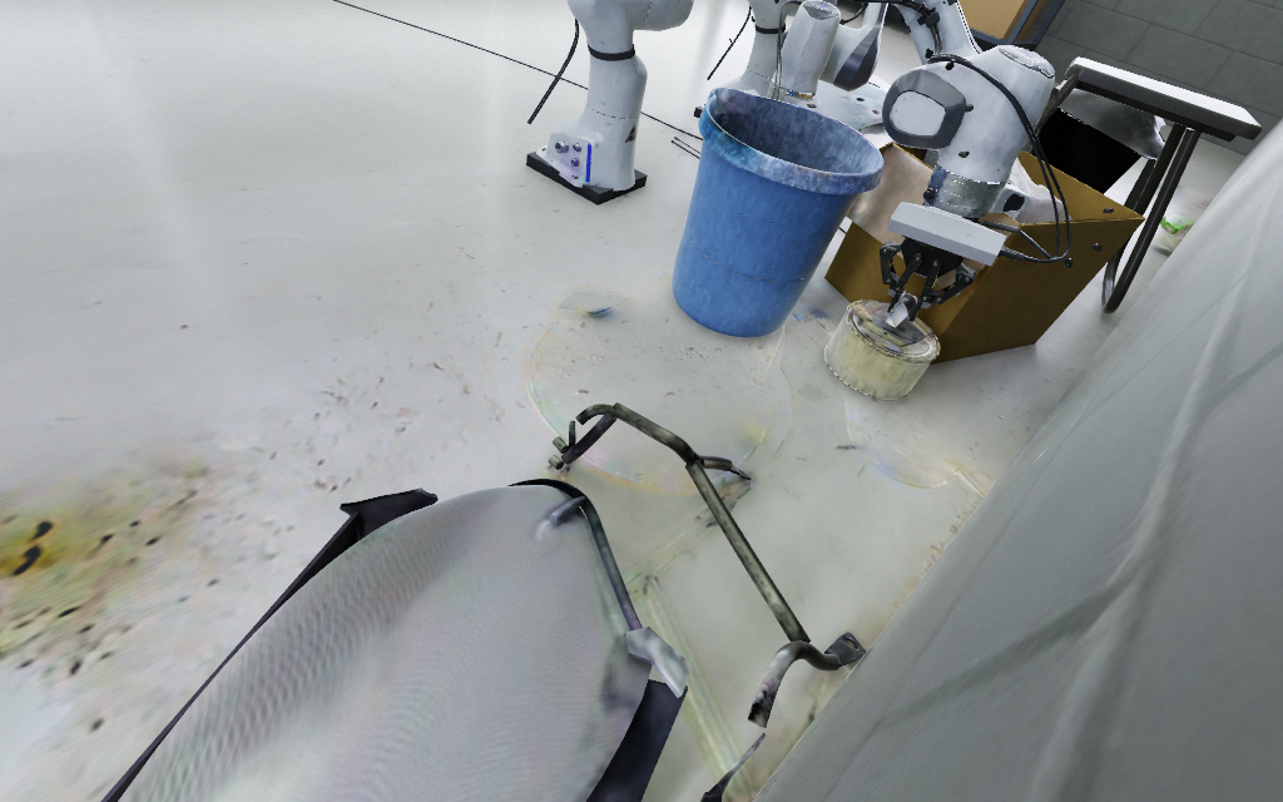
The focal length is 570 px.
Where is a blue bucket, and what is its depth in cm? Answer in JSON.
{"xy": [817, 173], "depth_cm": 73.9}
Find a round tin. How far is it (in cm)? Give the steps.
Position in the image: (876, 382)
Edges: (838, 326), (919, 378)
Size in pixels = sqrt((919 - 838)**2 + (378 - 326)**2) = 96 px
Physical size ~ 14.6 cm
Depth = focal length * physical size / size in pixels = 570 * 14.6 / 96 = 86.7 cm
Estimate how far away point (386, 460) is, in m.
0.645
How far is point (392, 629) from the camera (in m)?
0.331
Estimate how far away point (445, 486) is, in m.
0.637
